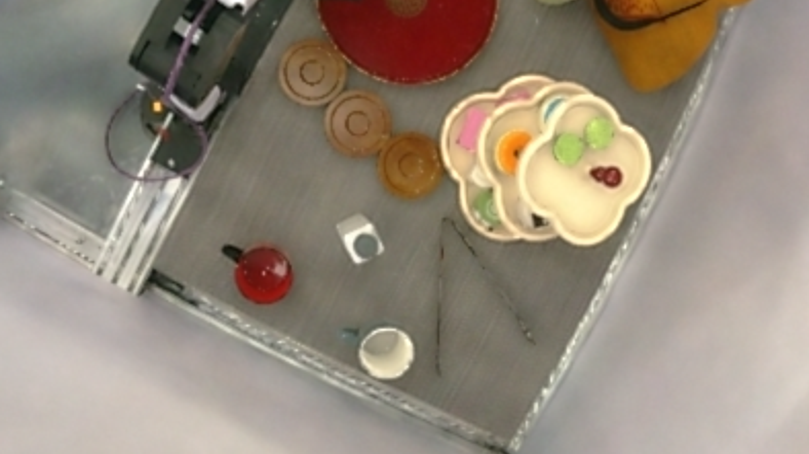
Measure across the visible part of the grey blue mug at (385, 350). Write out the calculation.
Physical span ~ 9.7 cm
Edges: (363, 324), (402, 371)
Apparent span = sqrt((402 - 363)**2 + (371 - 324)**2) = 61 px
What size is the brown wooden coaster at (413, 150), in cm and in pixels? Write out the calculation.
Physical span ~ 10.9 cm
Edges: (387, 188), (434, 141)
Apparent span = sqrt((434 - 387)**2 + (188 - 141)**2) = 66 px
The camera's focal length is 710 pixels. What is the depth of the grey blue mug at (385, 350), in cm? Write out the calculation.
Distance from the camera = focal length * physical span / apparent span = 710 * 9.7 / 61 = 112.9 cm
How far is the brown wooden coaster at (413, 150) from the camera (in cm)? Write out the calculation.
Distance from the camera = focal length * physical span / apparent span = 710 * 10.9 / 66 = 117.3 cm
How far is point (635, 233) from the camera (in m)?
1.232
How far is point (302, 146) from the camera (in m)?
1.157
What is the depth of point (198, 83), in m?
0.732
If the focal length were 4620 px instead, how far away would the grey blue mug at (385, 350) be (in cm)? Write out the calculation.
Distance from the camera = focal length * physical span / apparent span = 4620 * 9.7 / 61 = 734.7 cm
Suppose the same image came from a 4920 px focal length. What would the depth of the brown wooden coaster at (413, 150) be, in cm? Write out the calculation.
Distance from the camera = focal length * physical span / apparent span = 4920 * 10.9 / 66 = 812.5 cm
